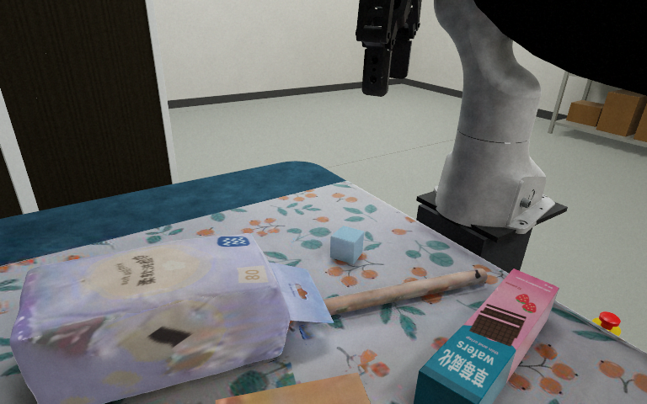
The wooden rolling pin seen at (x=344, y=306) and the light blue cube block seen at (x=351, y=250): distance? Reply in plain English.
=> Straight-line distance, the wooden rolling pin seen at (x=344, y=306) to the light blue cube block seen at (x=351, y=250): 10.5 cm.
the light blue cube block seen at (x=351, y=250) further than 40 cm from cam
(Y/N)
=> Y
Which is at less depth: the wooden rolling pin seen at (x=344, y=306) or the purple tissue pack seen at (x=168, y=331)? Reply in plain English.
=> Of the wooden rolling pin seen at (x=344, y=306) and the purple tissue pack seen at (x=168, y=331), the one in front from the camera's view is the purple tissue pack.
Quick one: depth of the spot at (x=227, y=276)? Reply in plain English.
=> The depth at the spot at (x=227, y=276) is 38.0 cm.
From the spot at (x=154, y=342), how far is the purple tissue pack seen at (x=168, y=331)? Reply in plain English.
=> Between the spot at (x=154, y=342) and the purple tissue pack seen at (x=168, y=331), the distance is 1.4 cm.
Depth comparison between the spot at (x=473, y=206) and the spot at (x=154, y=342): which is farther? Reply in plain English.
=> Of the spot at (x=473, y=206) and the spot at (x=154, y=342), the more distant from the viewpoint is the spot at (x=473, y=206).
